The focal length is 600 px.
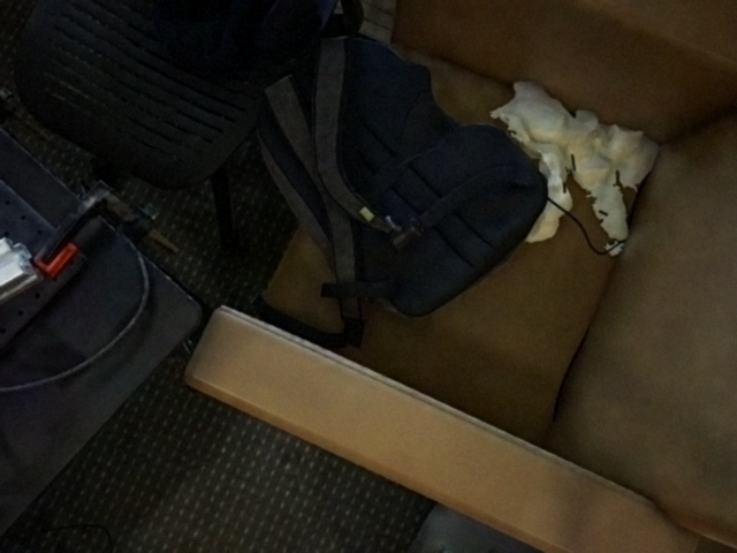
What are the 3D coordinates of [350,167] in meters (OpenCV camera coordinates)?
(-0.029, -0.175, 0.958)

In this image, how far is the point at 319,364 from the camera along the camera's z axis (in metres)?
0.71

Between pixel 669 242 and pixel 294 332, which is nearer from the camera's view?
pixel 669 242

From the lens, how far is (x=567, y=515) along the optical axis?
68.6 cm

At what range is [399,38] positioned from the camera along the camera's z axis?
1069mm

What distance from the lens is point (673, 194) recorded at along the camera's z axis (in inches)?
34.53

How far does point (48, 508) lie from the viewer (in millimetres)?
1268

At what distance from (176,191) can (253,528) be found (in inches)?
30.40

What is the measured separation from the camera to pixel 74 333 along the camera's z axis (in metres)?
0.66

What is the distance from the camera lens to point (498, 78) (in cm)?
104.8

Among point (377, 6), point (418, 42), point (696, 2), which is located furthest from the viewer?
point (377, 6)

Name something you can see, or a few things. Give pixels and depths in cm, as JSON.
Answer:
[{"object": "black chair", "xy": [220, 122], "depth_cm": 98.2}, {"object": "white cloth", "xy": [617, 144], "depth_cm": 99.1}, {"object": "dark backpack", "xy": [350, 153], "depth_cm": 96.1}]

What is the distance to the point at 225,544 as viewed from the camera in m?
1.27

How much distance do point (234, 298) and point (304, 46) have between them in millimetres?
596

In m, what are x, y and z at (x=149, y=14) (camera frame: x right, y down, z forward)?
(-0.383, -0.458, 1.041)

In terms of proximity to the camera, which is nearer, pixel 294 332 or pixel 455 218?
pixel 455 218

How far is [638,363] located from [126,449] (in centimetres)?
105.2

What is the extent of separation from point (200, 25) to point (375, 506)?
100.6 cm
